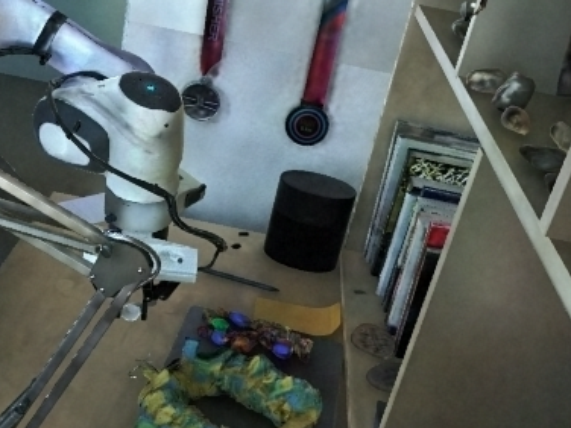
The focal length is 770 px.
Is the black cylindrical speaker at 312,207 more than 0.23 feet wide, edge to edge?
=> yep
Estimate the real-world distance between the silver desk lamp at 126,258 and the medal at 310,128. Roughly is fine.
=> Looks like 3 feet.
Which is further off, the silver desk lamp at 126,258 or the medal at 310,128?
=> The medal, by depth.
